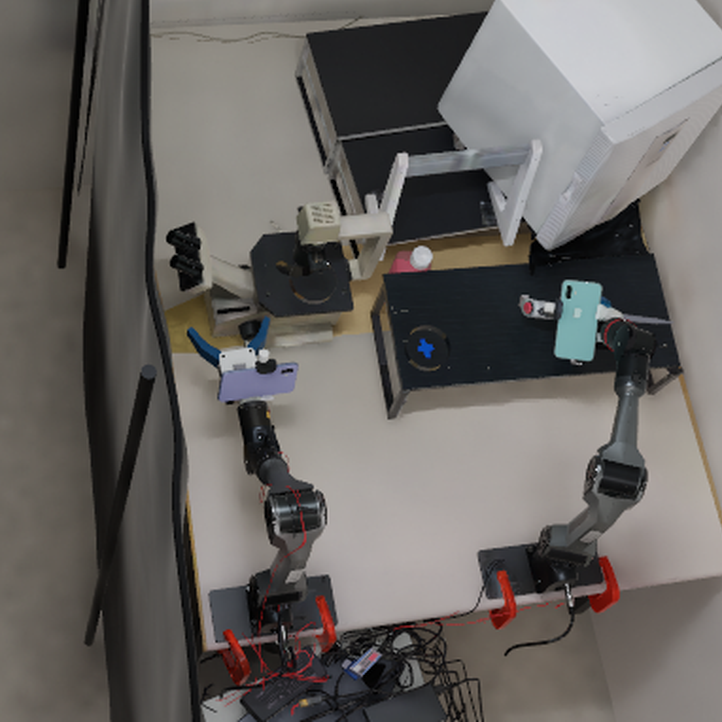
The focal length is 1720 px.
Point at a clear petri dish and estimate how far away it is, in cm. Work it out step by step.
Position in the image: (435, 352)
Edges: (410, 331), (443, 364)
Size in the image = sqrt((443 - 410)**2 + (364 - 331)**2) = 47 px
Real size ~ 9.3 cm
Distance = focal length * real size / size in the image = 1720 * 9.3 / 47 = 340.3 cm
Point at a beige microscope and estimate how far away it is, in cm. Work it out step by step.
Position in the image: (223, 284)
Edges: (192, 292), (377, 263)
Size in the image = sqrt((377 - 192)**2 + (292 - 263)**2) = 187 px
Real size ~ 37.7 cm
Distance = focal length * real size / size in the image = 1720 * 37.7 / 187 = 346.8 cm
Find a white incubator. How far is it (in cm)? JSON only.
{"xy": [609, 140], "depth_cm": 308.0}
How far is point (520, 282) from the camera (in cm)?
348.1
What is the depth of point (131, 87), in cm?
271.7
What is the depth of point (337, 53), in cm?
361.6
